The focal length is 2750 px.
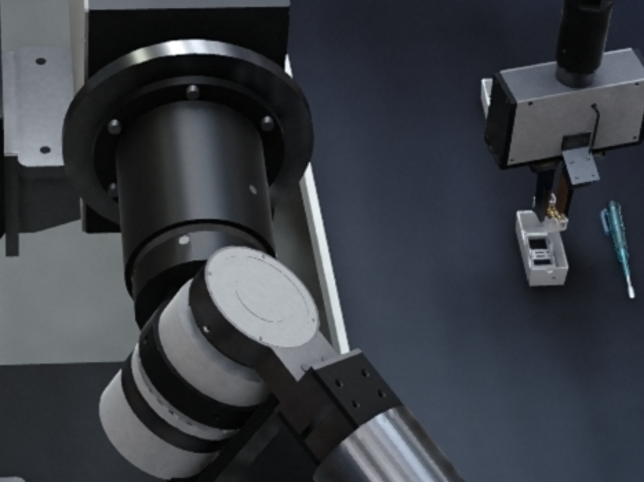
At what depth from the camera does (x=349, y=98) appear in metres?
2.778

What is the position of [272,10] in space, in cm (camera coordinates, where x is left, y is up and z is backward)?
(3.9, 18.4, -218.5)

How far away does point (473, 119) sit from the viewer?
9.086ft

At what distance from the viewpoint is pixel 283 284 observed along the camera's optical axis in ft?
6.706

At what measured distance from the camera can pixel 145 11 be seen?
2172 millimetres

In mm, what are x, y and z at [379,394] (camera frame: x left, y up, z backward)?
(-42, -111, -1992)

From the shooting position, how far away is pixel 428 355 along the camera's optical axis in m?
2.536

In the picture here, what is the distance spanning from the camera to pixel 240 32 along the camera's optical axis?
219.8 centimetres

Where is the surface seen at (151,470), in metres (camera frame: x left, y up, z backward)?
(0.129, -0.173, -2.072)

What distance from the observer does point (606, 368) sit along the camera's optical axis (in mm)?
2541

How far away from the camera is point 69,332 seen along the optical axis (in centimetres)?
354.4

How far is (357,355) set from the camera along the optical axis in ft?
6.572
